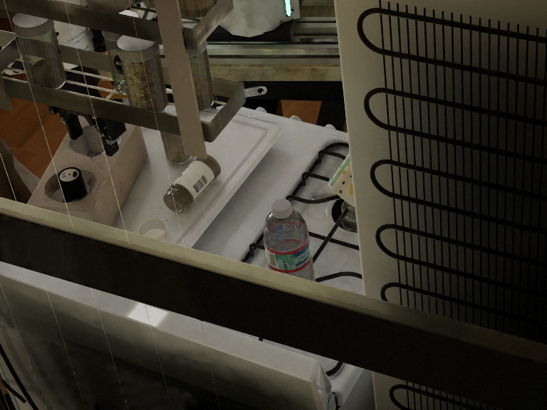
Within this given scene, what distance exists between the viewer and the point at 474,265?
133.0 cm

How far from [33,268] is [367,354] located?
19.17 inches

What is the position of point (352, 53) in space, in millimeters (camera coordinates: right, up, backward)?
(79, 152, -1200)

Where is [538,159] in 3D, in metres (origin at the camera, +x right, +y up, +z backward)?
(0.259, 0.044, -1.175)

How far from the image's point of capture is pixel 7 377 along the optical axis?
1.976m

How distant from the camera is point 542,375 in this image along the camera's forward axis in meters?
1.285

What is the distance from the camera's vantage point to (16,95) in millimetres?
1398

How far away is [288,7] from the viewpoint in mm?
2312

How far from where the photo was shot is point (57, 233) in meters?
1.529

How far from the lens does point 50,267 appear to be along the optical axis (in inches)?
62.50

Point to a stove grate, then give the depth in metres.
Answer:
(319, 161), 1.981 metres

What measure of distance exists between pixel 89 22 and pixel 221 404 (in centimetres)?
64.0

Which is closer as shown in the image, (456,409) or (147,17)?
(456,409)

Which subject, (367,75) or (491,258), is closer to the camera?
(367,75)

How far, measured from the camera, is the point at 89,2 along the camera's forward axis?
49.52 inches

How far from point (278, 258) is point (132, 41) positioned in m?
0.480

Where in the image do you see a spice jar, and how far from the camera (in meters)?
(134, 82), 1.298 meters

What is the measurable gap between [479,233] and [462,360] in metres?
0.146

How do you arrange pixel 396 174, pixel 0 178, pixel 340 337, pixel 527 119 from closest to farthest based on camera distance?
pixel 527 119 → pixel 396 174 → pixel 340 337 → pixel 0 178
